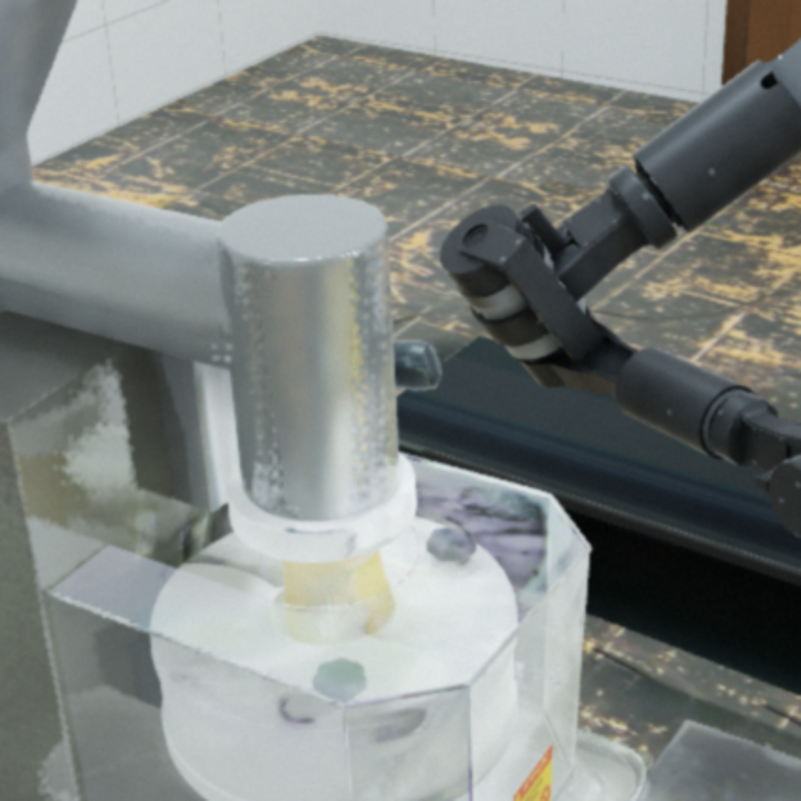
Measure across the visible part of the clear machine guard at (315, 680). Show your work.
Physical size: about 34.6 cm
Edges: (64, 680), (579, 680)
Size in pixels = 579 - 64 = 515 px
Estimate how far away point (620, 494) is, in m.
2.654
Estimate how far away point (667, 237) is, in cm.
132.8
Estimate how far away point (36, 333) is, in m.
1.084
